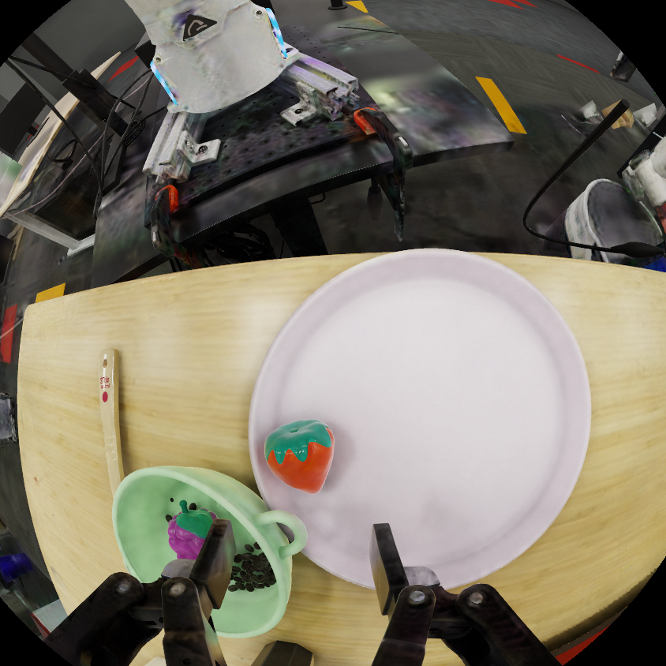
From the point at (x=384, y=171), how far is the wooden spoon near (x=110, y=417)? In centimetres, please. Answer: ~38.1 centimetres
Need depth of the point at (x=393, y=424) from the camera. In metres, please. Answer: ~0.185 metres
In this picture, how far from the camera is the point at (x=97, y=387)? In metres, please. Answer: ~0.233 metres
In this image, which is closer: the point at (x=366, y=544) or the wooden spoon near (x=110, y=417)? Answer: The point at (x=366, y=544)
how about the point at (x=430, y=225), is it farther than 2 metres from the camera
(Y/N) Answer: N
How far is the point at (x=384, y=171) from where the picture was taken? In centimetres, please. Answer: ~27.5 centimetres
